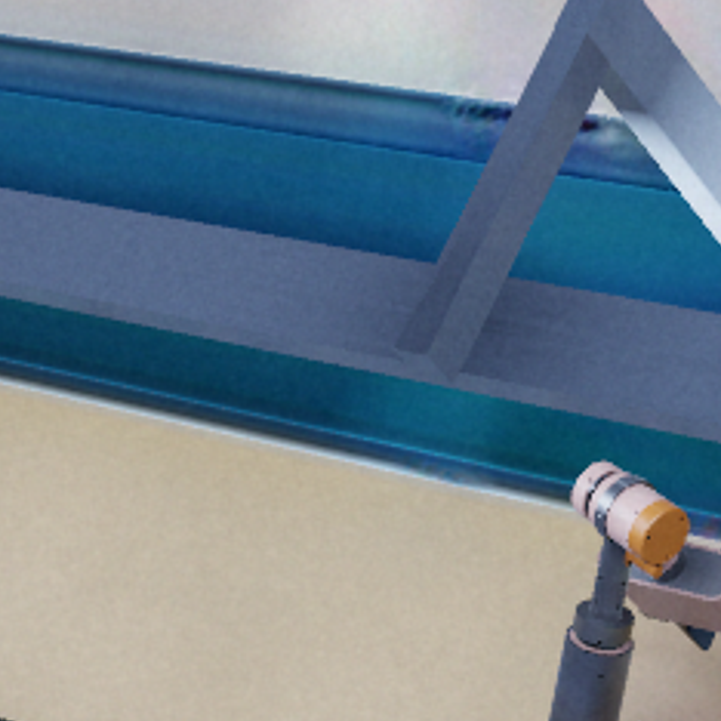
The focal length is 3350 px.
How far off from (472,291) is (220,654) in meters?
1.223

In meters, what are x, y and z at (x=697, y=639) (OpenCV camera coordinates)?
(0.308, 0.255, 3.060)

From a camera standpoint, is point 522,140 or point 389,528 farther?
point 389,528

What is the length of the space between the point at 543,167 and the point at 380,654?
3.595 ft

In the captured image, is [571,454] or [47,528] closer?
[571,454]

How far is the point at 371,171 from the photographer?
12.357 ft

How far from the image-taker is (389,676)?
3.371 m

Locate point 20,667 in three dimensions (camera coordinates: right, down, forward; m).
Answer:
(-0.366, 0.330, 3.634)

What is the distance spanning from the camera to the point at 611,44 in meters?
2.429

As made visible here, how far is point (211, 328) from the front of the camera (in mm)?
2514

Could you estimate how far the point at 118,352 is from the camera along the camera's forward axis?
12.528ft

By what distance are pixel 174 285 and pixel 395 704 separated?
0.915 metres

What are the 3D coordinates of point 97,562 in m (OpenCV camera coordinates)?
(-0.286, 0.219, 3.657)

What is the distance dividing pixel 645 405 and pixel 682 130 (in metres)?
0.336

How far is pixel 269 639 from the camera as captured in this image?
3476 mm

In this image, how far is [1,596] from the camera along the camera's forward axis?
370.4cm

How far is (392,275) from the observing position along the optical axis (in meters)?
2.434

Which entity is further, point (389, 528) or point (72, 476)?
point (72, 476)

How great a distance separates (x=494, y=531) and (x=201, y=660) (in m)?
0.349

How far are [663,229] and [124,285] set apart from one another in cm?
105.8

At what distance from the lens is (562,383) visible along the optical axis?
2300 mm

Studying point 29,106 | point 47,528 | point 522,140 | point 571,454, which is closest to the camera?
point 522,140

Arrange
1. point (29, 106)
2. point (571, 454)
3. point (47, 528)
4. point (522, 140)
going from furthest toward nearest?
1. point (29, 106)
2. point (47, 528)
3. point (571, 454)
4. point (522, 140)
